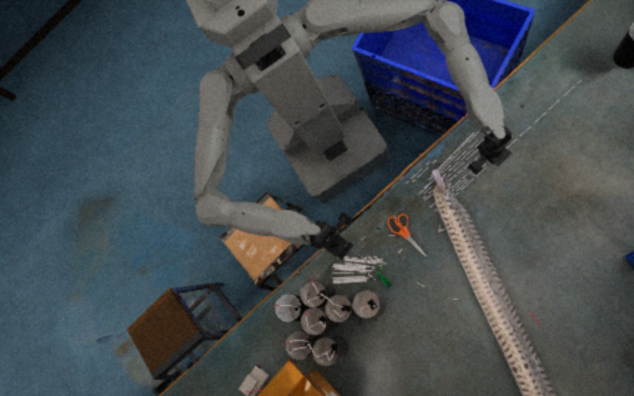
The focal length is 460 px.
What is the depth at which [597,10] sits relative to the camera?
5.641ft

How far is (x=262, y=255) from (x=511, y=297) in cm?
108.6

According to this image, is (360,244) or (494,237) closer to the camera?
(494,237)

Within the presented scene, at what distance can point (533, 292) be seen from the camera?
155.0 centimetres

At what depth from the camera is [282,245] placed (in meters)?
2.109

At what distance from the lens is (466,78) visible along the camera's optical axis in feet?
4.858

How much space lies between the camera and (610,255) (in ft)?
4.965

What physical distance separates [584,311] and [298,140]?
1.539 m

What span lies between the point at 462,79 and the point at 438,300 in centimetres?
76.8

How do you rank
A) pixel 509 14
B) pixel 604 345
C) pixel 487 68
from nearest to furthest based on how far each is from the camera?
pixel 604 345
pixel 509 14
pixel 487 68

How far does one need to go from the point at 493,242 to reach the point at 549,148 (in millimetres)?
403

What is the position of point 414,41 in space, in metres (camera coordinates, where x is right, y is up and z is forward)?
(0.521, 0.828, 2.440)

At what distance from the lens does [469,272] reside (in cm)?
159.9

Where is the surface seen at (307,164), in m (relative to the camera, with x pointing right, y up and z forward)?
(-0.051, 0.185, 2.532)

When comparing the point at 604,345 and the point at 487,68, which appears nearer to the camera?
the point at 604,345

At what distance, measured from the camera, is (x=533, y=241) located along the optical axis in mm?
1588

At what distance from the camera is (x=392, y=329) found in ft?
5.403
